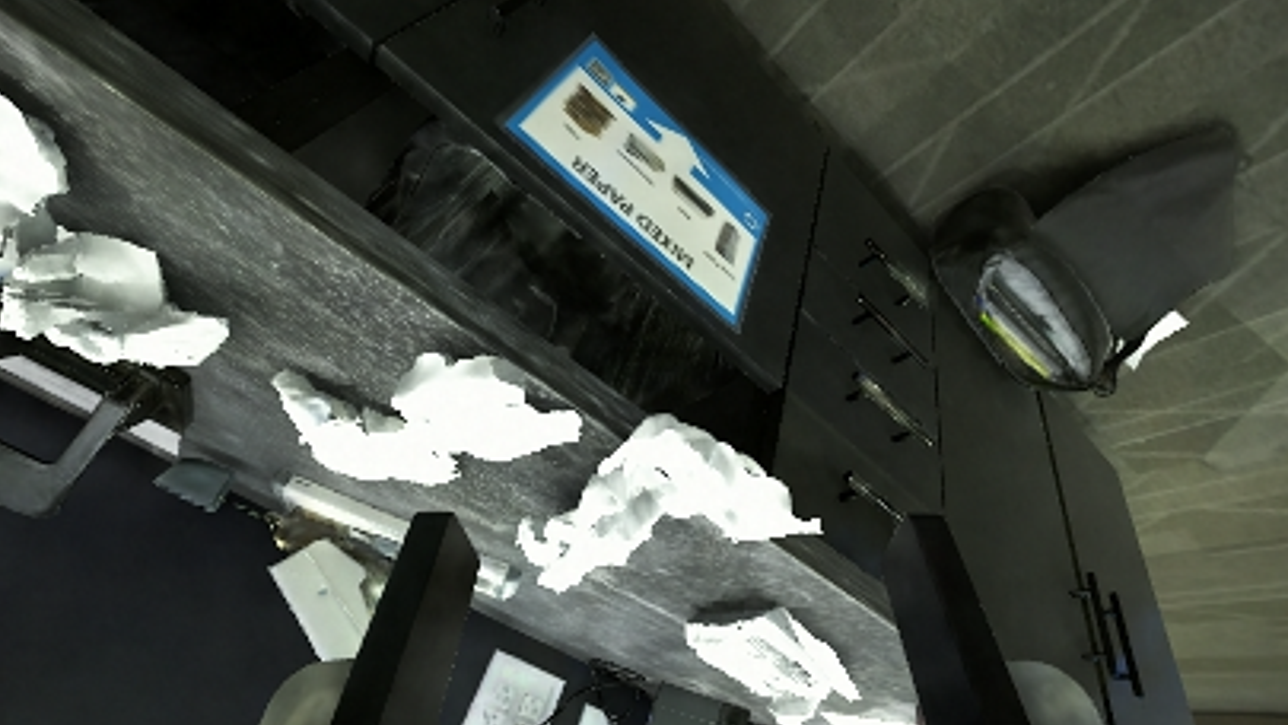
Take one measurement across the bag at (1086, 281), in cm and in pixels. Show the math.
Physical size ~ 50.0 cm
Edge pixels: (964, 316), (1233, 241)
Apparent size = sqrt((1233 - 964)**2 + (316 - 241)**2) = 279 px
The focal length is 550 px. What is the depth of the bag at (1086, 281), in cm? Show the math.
Distance = focal length * physical size / apparent size = 550 * 50.0 / 279 = 98.6 cm
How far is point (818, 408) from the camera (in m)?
0.610
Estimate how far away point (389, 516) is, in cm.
64.4
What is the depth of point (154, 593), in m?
0.662
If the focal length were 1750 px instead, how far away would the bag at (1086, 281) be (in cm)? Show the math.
Distance = focal length * physical size / apparent size = 1750 * 50.0 / 279 = 313.6 cm
